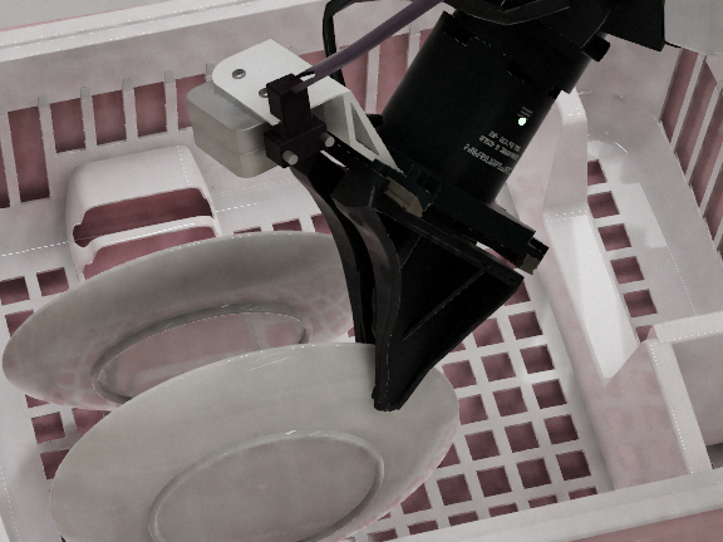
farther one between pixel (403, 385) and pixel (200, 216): Pixel (200, 216)
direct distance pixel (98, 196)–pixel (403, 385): 0.27 metres
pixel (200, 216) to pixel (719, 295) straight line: 0.26 metres
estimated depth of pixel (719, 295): 1.54 metres
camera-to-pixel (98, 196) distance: 1.51 metres
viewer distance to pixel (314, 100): 1.19 metres
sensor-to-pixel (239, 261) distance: 1.36 metres
